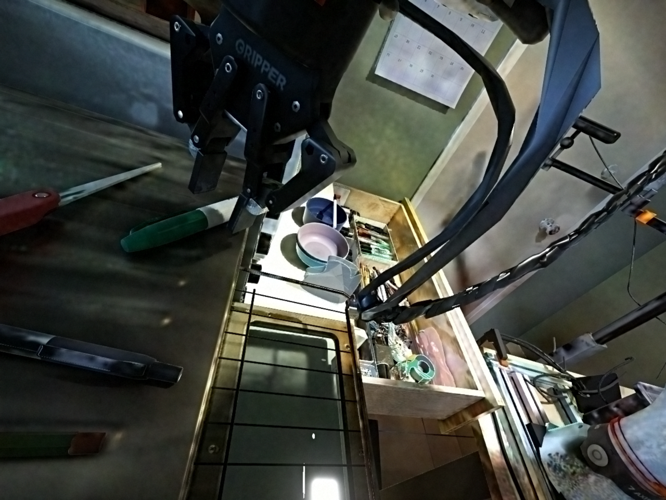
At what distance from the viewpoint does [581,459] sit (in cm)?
53.4

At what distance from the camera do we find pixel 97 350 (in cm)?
12.6

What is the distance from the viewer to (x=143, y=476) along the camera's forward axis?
11.1cm

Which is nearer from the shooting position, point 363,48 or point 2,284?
point 2,284

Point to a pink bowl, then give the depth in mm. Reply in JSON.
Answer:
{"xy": [319, 236], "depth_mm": 653}

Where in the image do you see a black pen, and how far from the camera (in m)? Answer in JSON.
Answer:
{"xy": [15, 335], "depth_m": 0.120}

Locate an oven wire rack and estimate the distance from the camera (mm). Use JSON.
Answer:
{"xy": [357, 391], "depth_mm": 296}

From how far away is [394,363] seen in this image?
2.423 feet

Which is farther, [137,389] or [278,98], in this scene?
[278,98]

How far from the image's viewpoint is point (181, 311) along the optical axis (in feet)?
0.541

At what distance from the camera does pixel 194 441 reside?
0.411ft

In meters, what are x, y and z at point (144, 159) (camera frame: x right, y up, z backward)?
(-0.170, 0.082, -0.254)

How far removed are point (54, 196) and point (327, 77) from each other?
0.177 meters

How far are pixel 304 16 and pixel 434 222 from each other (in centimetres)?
130.9

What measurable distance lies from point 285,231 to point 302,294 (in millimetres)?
182

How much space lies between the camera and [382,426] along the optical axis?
1356 millimetres

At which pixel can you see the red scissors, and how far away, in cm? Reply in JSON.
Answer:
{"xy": [17, 215], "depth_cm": 15.1}

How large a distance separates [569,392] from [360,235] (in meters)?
0.765

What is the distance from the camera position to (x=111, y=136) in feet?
0.853

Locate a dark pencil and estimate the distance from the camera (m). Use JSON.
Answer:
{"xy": [67, 442], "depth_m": 0.105}

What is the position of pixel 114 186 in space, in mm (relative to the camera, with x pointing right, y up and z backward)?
(-168, 49, -216)

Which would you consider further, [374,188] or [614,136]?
[374,188]
